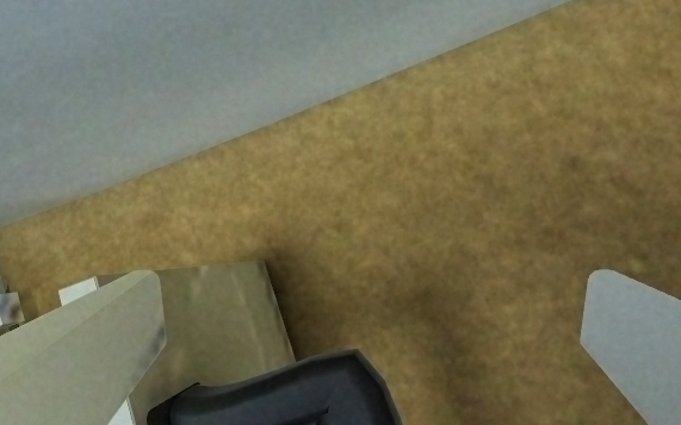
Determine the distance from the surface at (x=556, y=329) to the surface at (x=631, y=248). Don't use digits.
Seven centimetres
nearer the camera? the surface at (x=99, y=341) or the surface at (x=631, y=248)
The surface at (x=99, y=341)
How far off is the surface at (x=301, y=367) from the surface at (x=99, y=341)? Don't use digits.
Twelve centimetres
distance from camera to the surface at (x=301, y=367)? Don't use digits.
Seventeen centimetres
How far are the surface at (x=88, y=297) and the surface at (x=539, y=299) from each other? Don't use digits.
Twenty-nine centimetres
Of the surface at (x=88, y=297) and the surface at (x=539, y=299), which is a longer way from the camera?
The surface at (x=539, y=299)
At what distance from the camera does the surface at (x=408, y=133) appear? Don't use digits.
Thirty-two centimetres
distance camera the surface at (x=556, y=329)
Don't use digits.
Thirty centimetres
